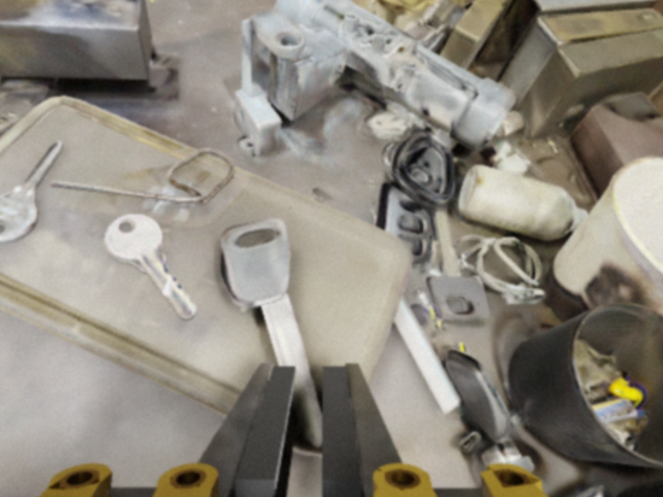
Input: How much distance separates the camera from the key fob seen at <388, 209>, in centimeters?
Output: 27.0
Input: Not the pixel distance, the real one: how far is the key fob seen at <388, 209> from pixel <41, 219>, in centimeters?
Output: 17.1
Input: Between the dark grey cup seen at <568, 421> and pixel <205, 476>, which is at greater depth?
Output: dark grey cup seen at <568, 421>
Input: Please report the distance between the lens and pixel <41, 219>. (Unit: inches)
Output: 7.6
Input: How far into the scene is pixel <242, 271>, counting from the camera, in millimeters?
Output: 174
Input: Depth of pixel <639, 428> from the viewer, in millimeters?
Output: 222
